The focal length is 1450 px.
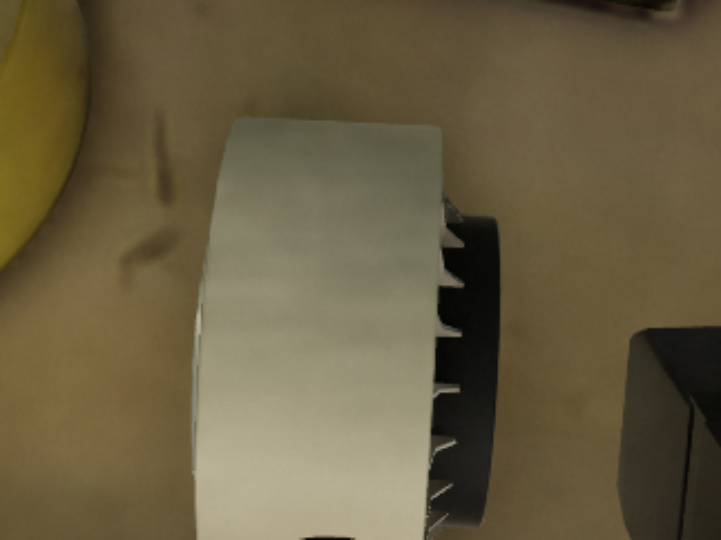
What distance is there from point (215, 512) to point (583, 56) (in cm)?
11.6

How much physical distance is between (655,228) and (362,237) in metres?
0.085

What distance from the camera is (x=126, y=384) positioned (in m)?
0.234

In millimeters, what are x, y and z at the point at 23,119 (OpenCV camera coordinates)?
(-50, -22, 212)

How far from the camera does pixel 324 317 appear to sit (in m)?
0.168

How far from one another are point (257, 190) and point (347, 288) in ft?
0.057

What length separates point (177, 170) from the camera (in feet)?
0.801

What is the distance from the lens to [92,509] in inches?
9.00

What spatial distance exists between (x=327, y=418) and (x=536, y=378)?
7.4 cm

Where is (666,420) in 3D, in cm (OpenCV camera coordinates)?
(2.2, 1.1, 10.7)

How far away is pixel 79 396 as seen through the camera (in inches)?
9.20

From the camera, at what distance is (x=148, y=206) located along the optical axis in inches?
9.55

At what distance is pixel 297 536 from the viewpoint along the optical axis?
173 mm

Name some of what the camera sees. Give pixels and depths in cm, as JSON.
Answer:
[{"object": "stator", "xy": [407, 340], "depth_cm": 16.7}]

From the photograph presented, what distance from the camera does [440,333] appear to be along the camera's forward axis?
177mm
